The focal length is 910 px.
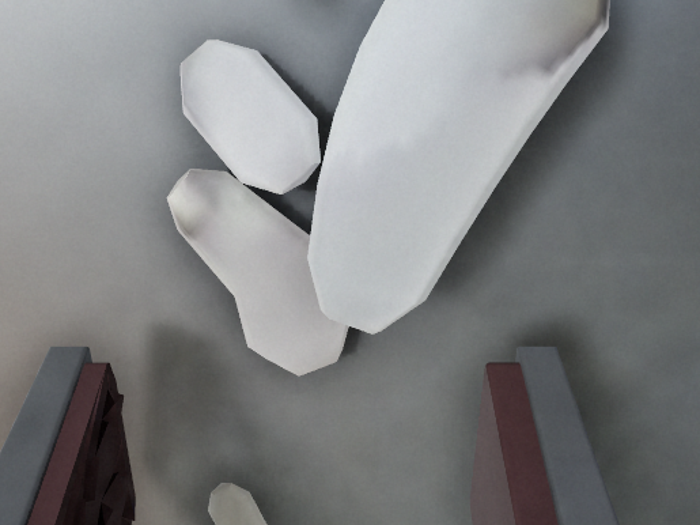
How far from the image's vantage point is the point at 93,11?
0.09m

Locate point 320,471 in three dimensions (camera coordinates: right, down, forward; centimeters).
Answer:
(-0.3, 2.4, 10.6)

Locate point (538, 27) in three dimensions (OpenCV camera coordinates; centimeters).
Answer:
(1.3, -1.6, 6.2)

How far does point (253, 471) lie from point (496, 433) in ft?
0.13

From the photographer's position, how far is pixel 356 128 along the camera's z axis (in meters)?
0.07

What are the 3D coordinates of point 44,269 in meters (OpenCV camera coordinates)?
(-0.032, 0.001, 0.095)

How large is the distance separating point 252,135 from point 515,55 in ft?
0.09

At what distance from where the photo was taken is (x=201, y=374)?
0.10 metres

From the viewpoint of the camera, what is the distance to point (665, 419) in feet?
0.35

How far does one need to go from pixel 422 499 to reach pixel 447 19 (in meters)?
0.06

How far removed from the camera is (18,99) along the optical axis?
0.291 ft

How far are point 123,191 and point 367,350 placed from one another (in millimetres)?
31

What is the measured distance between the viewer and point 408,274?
0.07 m

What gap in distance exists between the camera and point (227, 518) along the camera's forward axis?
9.7 centimetres

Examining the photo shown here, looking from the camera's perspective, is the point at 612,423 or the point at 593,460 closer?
the point at 593,460

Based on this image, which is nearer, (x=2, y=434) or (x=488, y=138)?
(x=488, y=138)

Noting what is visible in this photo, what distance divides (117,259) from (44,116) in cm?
1.6

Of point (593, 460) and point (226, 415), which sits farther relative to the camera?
point (226, 415)

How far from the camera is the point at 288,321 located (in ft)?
0.30

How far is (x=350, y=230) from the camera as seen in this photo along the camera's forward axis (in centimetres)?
6.8

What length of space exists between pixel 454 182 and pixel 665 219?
0.130 feet
